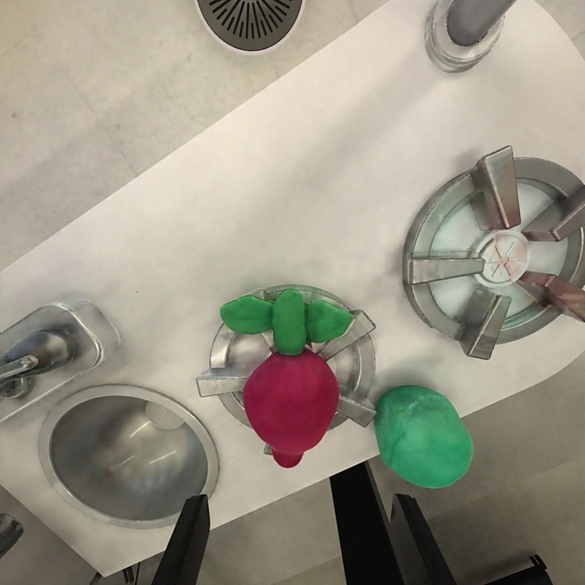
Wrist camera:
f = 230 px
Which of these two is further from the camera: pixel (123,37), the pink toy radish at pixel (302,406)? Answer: pixel (123,37)
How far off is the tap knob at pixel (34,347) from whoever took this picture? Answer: 0.146 meters
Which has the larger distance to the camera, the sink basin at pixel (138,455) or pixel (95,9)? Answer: pixel (95,9)
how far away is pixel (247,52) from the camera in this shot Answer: 0.501 meters
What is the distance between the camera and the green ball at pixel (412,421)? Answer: 0.155 meters
